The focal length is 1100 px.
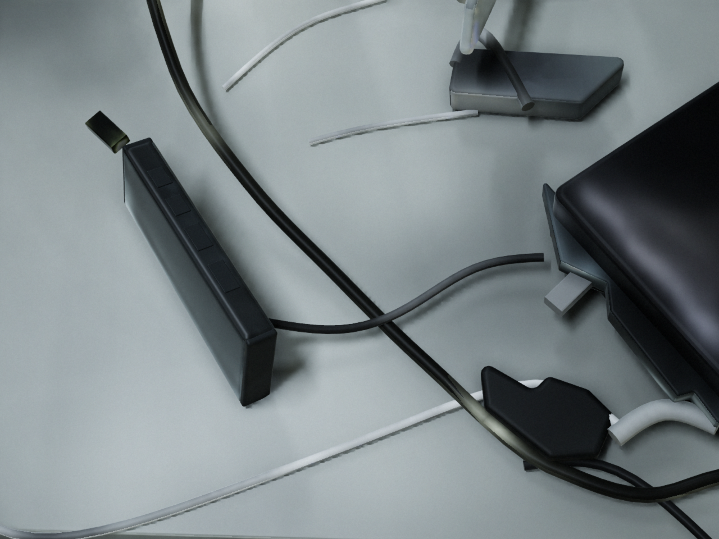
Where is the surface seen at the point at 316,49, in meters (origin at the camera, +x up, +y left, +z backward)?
(0.100, 0.019, -0.498)

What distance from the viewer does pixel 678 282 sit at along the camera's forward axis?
39.4 centimetres

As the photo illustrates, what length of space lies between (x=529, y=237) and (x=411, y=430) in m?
0.094

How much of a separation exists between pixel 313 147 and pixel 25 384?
0.509 ft

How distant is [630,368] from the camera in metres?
0.421

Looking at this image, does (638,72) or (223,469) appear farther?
(638,72)

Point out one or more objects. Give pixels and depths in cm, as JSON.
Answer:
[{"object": "small hub", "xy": [190, 270], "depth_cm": 41.4}]

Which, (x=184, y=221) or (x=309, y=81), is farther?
(x=309, y=81)

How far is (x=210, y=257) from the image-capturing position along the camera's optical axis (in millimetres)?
408

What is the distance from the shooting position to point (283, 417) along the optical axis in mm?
427

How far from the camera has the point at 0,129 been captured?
0.496m

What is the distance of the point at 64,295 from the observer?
458mm

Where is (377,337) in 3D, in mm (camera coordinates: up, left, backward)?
(-27, -7, -437)

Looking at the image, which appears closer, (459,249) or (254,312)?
(254,312)

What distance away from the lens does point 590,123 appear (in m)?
0.468

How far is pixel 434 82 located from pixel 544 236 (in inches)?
3.48

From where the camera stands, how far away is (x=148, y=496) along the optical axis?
1.375 feet

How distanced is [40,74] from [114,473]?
195mm
